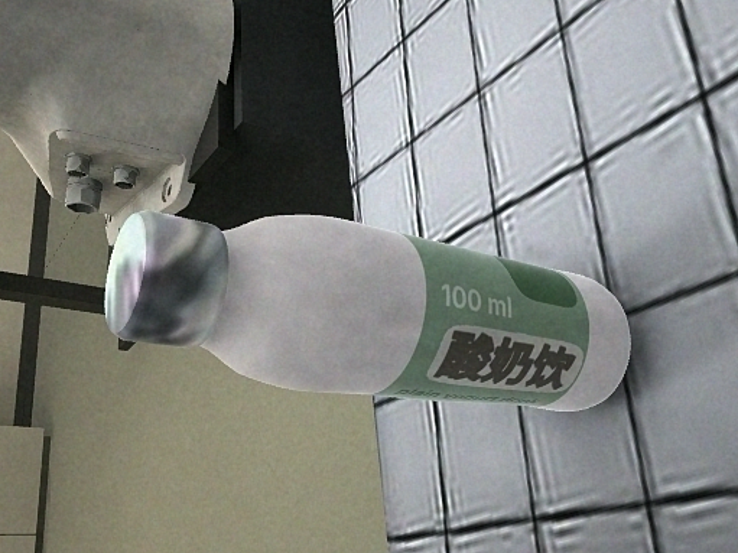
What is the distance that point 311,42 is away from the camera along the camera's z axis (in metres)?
0.526

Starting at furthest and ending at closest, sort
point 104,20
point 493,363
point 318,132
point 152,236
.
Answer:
point 318,132, point 104,20, point 493,363, point 152,236

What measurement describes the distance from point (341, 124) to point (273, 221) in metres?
0.364

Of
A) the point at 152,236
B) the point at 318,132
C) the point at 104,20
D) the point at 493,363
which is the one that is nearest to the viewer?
the point at 152,236

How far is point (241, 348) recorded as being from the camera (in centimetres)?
15.3

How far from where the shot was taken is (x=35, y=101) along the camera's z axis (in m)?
0.458

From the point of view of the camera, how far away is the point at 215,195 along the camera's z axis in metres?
0.545

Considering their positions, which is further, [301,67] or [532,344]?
[301,67]

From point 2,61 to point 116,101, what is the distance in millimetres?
63

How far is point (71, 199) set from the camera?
1.729ft

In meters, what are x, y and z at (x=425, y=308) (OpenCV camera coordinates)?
(0.012, 0.007, 0.164)

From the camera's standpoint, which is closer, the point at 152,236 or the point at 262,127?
the point at 152,236

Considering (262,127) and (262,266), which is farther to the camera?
(262,127)

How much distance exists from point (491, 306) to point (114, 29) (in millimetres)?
364

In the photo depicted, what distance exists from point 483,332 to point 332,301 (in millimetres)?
38

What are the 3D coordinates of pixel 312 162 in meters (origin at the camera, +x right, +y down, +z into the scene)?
(-0.037, -0.074, 0.514)

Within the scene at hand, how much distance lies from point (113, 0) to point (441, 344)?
0.378m

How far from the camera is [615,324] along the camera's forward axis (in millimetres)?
199

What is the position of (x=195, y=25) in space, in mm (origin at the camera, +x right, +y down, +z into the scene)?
(-105, -152, 479)

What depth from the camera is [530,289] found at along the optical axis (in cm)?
18.5

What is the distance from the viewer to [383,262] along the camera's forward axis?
0.161 meters

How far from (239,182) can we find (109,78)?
10.8 centimetres

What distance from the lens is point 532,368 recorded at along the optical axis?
18.4cm
